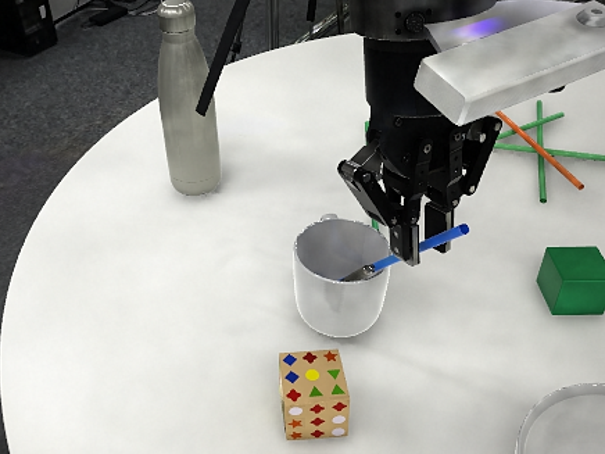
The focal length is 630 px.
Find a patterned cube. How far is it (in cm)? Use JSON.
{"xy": [317, 406], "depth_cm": 52.1}
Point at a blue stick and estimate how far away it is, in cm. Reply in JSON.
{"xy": [453, 233], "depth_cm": 44.9}
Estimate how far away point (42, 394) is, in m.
0.611
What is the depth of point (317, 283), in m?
0.575
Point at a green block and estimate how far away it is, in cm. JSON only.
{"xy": [576, 276], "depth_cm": 60.9}
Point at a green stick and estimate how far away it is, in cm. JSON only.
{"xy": [591, 157], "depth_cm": 82.3}
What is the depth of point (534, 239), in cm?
72.6
